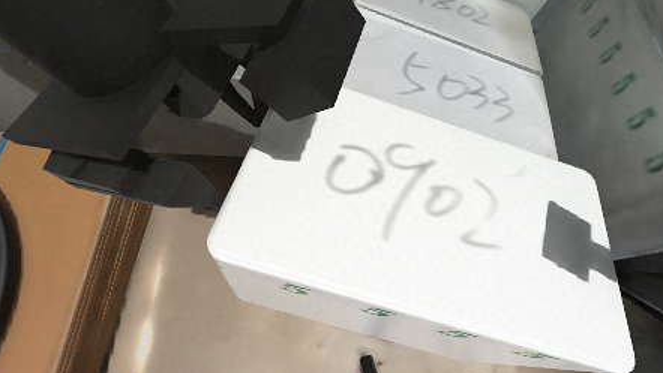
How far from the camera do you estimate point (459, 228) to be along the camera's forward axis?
191 mm

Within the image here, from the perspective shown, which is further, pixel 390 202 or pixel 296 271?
pixel 390 202

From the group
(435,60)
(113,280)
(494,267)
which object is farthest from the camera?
(113,280)

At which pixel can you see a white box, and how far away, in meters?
[519, 274], 0.184 meters

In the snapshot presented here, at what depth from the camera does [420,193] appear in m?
0.196

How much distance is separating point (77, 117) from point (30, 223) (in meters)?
0.324

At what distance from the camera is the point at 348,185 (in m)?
0.190

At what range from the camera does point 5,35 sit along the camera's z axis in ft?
0.344

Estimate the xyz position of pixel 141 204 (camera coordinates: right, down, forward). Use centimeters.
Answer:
(-28.3, 2.6, 48.4)

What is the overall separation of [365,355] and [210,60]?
0.494 m

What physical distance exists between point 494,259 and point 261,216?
14.0 centimetres

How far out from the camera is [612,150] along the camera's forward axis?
0.296 m

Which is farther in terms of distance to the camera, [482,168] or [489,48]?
[489,48]

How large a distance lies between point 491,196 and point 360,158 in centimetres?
9.3

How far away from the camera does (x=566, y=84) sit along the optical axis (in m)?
0.378

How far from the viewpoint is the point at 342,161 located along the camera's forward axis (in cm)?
19.7

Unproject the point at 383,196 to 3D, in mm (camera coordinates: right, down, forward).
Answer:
(33, 6, 190)

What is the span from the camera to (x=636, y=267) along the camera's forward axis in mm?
190
